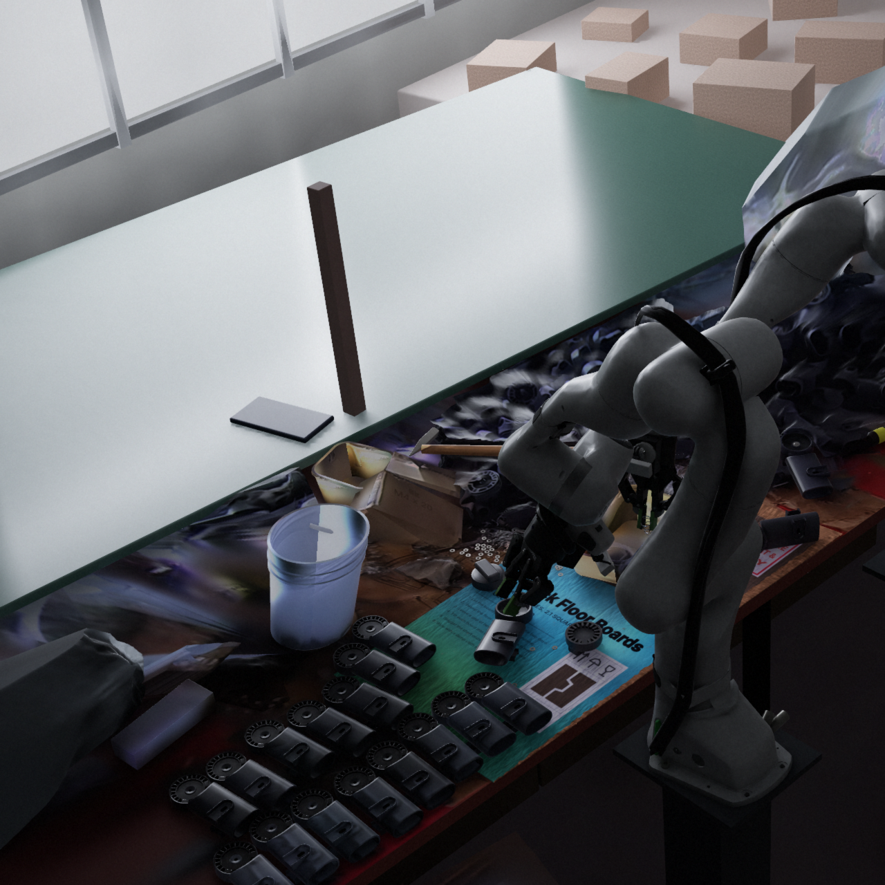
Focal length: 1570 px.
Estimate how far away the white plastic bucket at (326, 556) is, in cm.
274.8
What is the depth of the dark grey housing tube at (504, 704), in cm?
267.8
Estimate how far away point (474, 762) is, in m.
2.403
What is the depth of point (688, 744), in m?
2.315
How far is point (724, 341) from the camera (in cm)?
200.7
